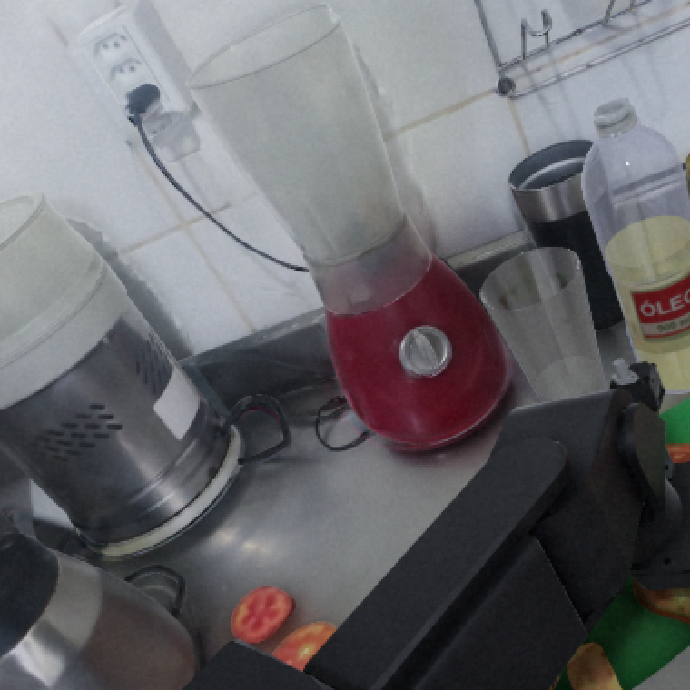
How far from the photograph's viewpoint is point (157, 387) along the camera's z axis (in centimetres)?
83.2

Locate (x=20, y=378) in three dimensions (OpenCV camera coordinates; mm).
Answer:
(-286, 32, 746)

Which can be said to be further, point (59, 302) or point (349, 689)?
point (59, 302)

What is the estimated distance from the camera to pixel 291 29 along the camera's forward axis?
2.460ft

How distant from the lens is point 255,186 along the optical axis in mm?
712

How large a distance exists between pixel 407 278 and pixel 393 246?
3.4cm

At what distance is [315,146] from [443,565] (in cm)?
41.8

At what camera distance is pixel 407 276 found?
74.7cm

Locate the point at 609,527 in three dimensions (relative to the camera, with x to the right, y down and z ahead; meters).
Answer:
(0.118, 0.081, 0.351)

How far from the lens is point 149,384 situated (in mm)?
824

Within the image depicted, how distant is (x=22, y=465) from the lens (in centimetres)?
82.7

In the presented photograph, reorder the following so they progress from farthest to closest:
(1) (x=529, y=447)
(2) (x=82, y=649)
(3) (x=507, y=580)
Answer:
(2) (x=82, y=649) → (1) (x=529, y=447) → (3) (x=507, y=580)

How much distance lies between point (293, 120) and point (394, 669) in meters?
0.460

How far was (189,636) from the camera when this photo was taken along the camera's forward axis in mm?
716

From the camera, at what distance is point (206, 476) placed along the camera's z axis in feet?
2.848

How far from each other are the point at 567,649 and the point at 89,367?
0.562 m

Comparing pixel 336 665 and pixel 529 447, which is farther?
pixel 529 447
